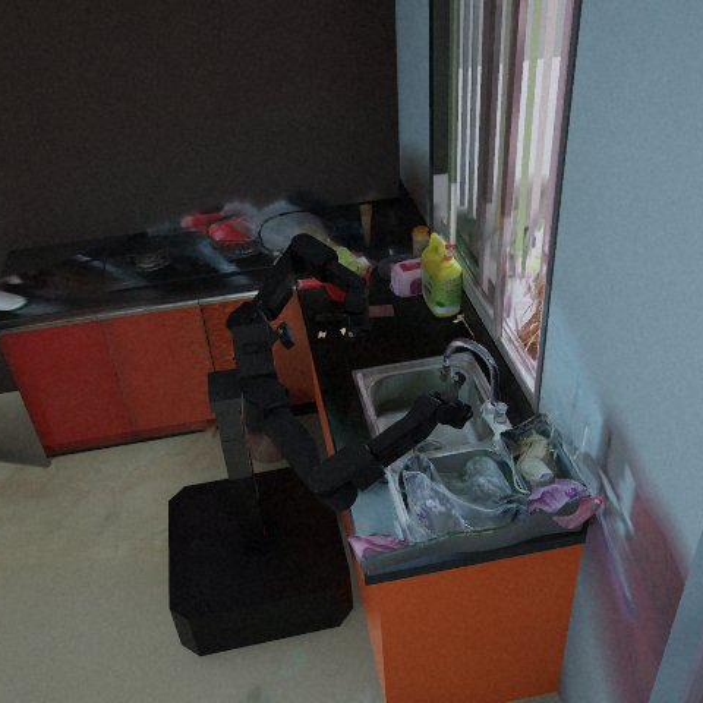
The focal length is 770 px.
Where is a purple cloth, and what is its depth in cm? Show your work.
Location: (560, 491)
Edges: (527, 505), (584, 486)
Apparent size = √((584 - 527)² + (505 - 486)²) = 60 px
True size ≈ 14.8 cm
Depth = focal length · true size / apparent size = 770 · 14.8 / 60 = 189.9 cm
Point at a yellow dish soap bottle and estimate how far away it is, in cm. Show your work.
Location: (448, 271)
Edges: (441, 239), (441, 317)
Apparent size = 317 - 239 = 78 px
True size ≈ 28.6 cm
Depth = focal length · true size / apparent size = 770 · 28.6 / 78 = 282.3 cm
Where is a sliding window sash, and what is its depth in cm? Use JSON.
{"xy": [473, 235], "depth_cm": 261.4}
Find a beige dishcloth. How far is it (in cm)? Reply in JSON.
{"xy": [535, 444], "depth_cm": 204.3}
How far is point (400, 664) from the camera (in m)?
2.216
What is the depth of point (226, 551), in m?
2.700
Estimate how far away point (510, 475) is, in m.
2.242
